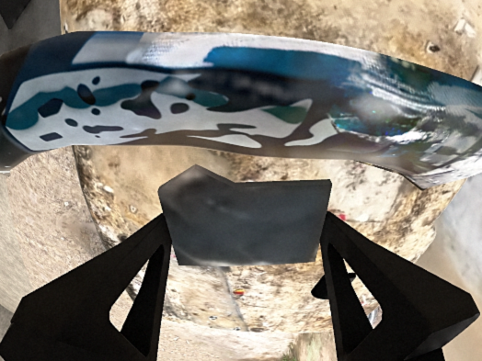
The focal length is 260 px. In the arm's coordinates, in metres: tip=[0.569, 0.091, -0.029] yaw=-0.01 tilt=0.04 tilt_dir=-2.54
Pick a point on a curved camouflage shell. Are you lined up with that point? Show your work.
Curved camouflage shell: at (391, 113)
Spot straight below the gripper: (248, 150)
Offset right in the picture ≈ 0.076 m
Offset up in the picture ≈ 0.045 m
Picture right, in the arm's axes = (cos(yaw), sin(yaw)) = (cos(-0.01), sin(-0.01)) = (1.000, -0.010)
Picture up, in the arm's axes = (-sin(yaw), cos(yaw)) = (0.010, 1.000)
Move = offset right × picture right + offset up × picture up = 0.076 × (1.000, -0.010) + 0.045 × (0.010, 1.000) = (0.076, 0.044) m
New position = tip + move = (0.569, 0.091) + (0.076, 0.044) = (0.645, 0.135) m
Length of the move = √(0.076² + 0.044²) = 0.088 m
Lined up (within 0.02 m)? 0.088 ≥ 0.02, so no
